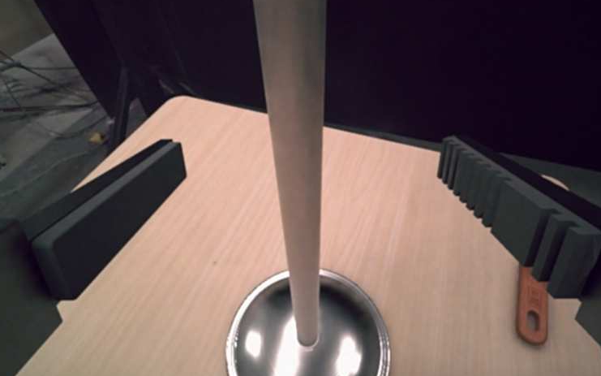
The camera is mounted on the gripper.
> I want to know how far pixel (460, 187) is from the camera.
84 mm
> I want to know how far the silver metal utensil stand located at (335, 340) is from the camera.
283 mm
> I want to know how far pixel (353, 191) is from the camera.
417 mm
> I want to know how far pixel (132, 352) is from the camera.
299 mm
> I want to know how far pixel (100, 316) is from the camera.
322 mm
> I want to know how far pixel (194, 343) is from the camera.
303 mm
